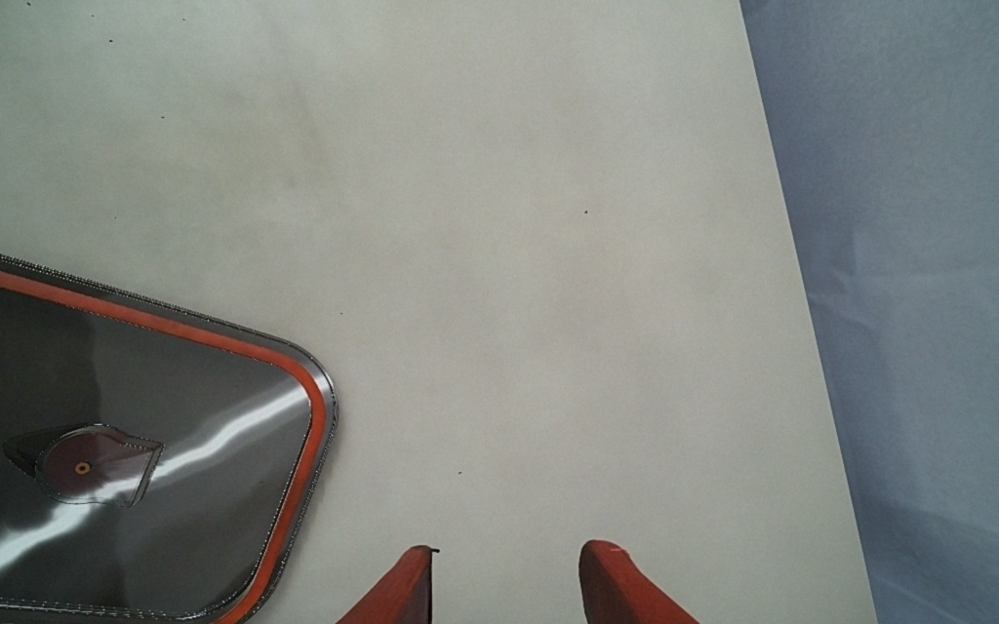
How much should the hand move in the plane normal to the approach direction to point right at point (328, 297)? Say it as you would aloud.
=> left: ninety-five millimetres, up: seventy-five millimetres
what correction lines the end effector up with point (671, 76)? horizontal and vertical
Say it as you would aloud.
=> right: one hundred twenty-one millimetres, up: two hundred thirty-three millimetres
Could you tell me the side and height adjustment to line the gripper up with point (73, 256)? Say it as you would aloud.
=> left: one hundred ninety-five millimetres, up: ninety-four millimetres
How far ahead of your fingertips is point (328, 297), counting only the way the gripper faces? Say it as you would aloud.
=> one hundred thirteen millimetres
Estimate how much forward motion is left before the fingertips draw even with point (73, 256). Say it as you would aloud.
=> seventy-eight millimetres
